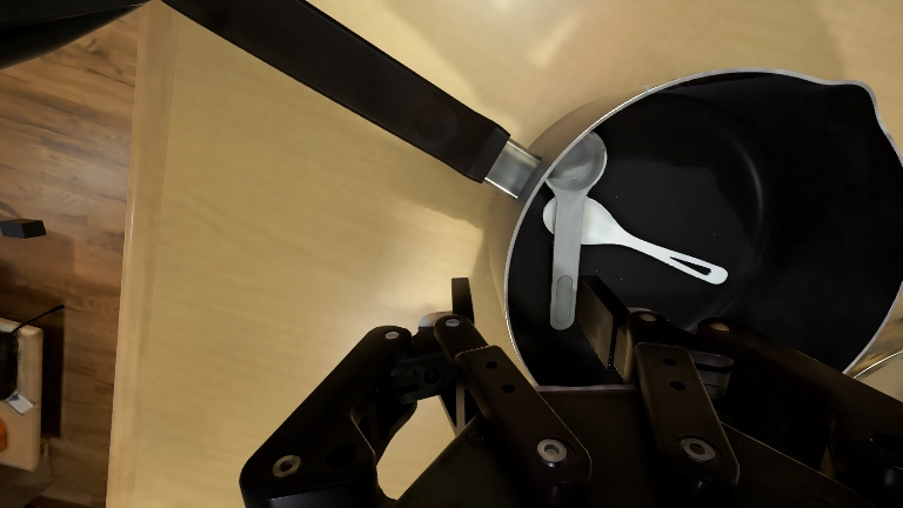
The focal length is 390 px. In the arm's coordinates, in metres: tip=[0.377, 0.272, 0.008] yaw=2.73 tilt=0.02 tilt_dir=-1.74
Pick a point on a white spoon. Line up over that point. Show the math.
White spoon: at (607, 229)
Going straight down, the gripper lands at: (497, 236)
Gap right in the image ≈ 0.080 m
Gap up in the image ≈ -0.002 m
Image right, in the arm's axes = (cos(yaw), sin(yaw)) = (cos(2.73), sin(2.73)) = (-0.916, 0.400)
Image up, in the arm's axes = (-sin(yaw), cos(yaw)) = (-0.400, -0.916)
Move = gap right × image right + gap up × image up = 0.080 × (-0.916, 0.400) + (-0.002) × (-0.400, -0.916) = (-0.072, 0.034) m
Goal = tip + move = (0.377, 0.272) + (-0.072, 0.034) = (0.305, 0.306) m
Distance to move = √((-0.072)² + 0.034²) = 0.080 m
Already lined up (within 0.02 m)? 0.080 ≥ 0.02, so no
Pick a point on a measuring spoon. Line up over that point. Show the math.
Measuring spoon: at (592, 148)
Going straight down, the gripper lands at: (497, 236)
Gap right in the image ≈ 0.063 m
Gap up in the image ≈ 0.054 m
Image right, in the arm's axes = (cos(yaw), sin(yaw)) = (cos(2.73), sin(2.73)) = (-0.916, 0.400)
Image up, in the arm's axes = (-sin(yaw), cos(yaw)) = (-0.400, -0.916)
Move = gap right × image right + gap up × image up = 0.063 × (-0.916, 0.400) + 0.054 × (-0.400, -0.916) = (-0.079, -0.024) m
Goal = tip + move = (0.377, 0.272) + (-0.079, -0.024) = (0.298, 0.248) m
Distance to move = √((-0.079)² + (-0.024)²) = 0.083 m
Already lined up (within 0.02 m)? 0.083 ≥ 0.02, so no
